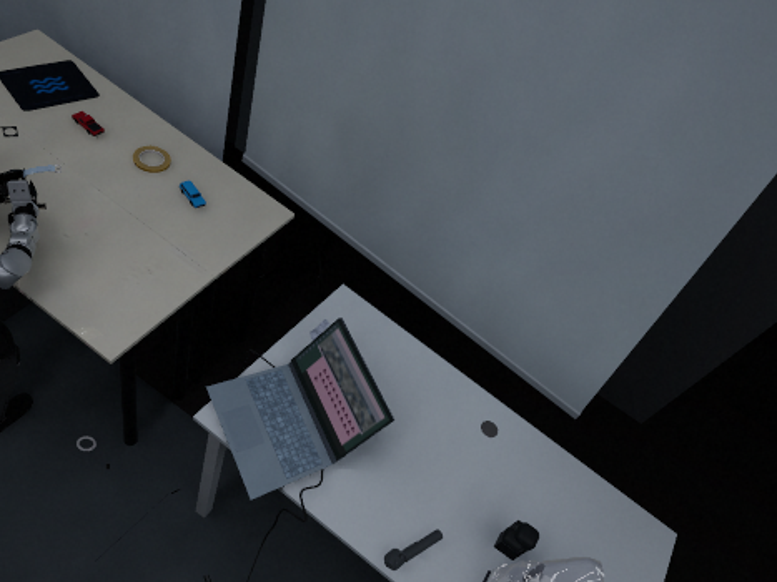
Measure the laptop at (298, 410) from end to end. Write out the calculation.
True span ≈ 40.7 cm
Edges: (229, 446), (370, 373)
Span in pixels = √((370 − 229)² + (446 − 373)²) = 159 px
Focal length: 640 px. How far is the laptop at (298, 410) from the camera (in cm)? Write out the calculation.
Distance from the camera = focal length × true span ÷ span in pixels = 640 × 40.7 ÷ 159 = 163.8 cm
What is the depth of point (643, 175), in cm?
154.0
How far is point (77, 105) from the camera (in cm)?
214.2
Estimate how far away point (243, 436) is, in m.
1.654
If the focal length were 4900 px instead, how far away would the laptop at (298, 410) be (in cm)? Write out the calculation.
Distance from the camera = focal length × true span ÷ span in pixels = 4900 × 40.7 ÷ 159 = 1254.3 cm
